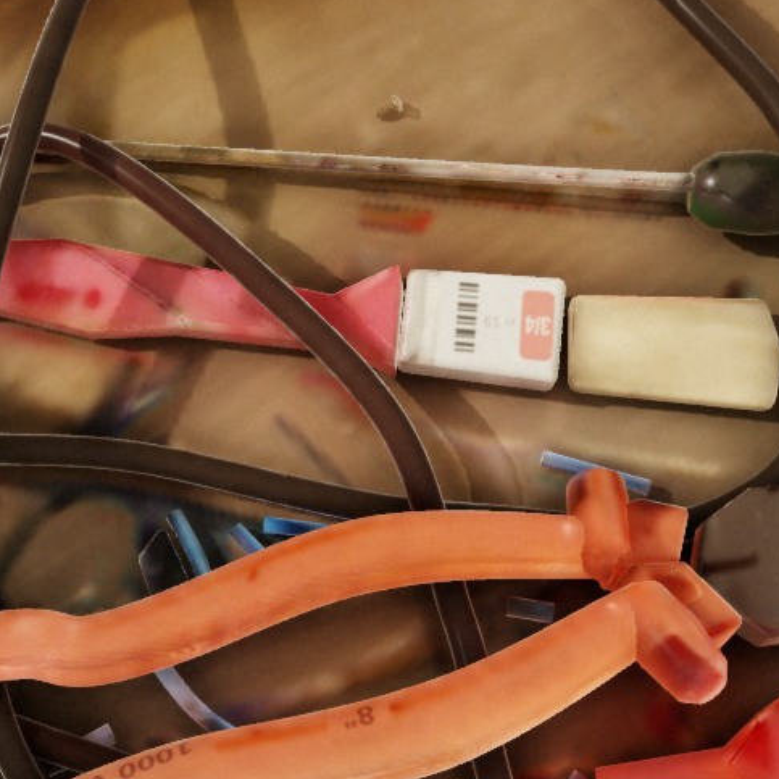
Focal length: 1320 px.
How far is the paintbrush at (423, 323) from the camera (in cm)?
28.5
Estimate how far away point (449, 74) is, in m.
0.301
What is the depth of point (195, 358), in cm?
28.6
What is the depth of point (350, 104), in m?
0.301
